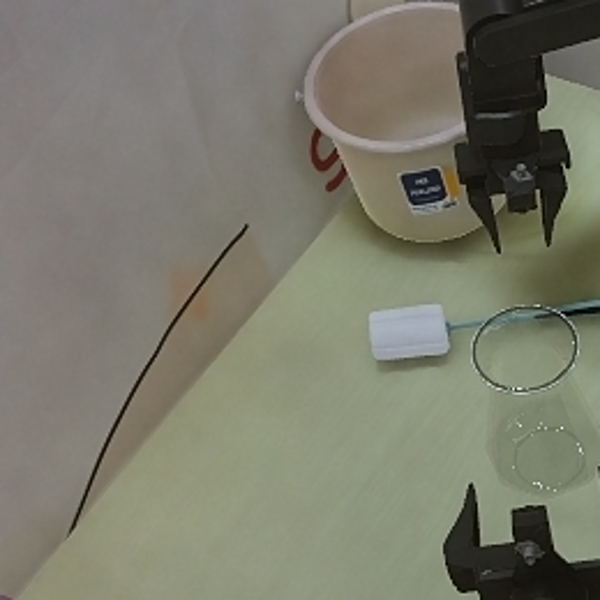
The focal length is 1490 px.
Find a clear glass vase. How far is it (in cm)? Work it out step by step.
Pixel: (525, 377)
Edges: (507, 307), (561, 495)
Span in pixels = sqrt((561 - 507)^2 + (495 - 307)^2) = 196 px
Real span ≈ 17.8 cm
Depth = focal length * real span / span in pixels = 1490 * 17.8 / 196 = 135.3 cm
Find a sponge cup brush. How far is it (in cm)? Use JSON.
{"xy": [428, 335], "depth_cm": 144.0}
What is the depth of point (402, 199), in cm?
150.6
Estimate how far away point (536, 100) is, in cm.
132.7
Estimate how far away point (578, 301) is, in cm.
147.7
